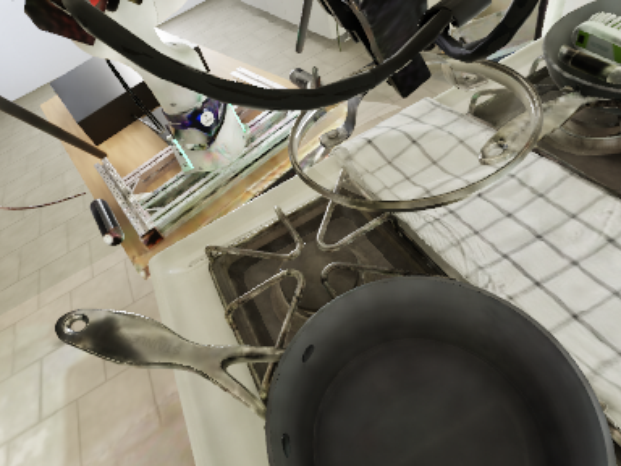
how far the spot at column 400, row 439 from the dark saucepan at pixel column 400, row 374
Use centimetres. 4.4 cm
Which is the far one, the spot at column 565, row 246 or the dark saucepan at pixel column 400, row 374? the spot at column 565, row 246
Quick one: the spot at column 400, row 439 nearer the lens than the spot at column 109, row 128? yes
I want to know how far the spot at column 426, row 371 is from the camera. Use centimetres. 29.1 cm
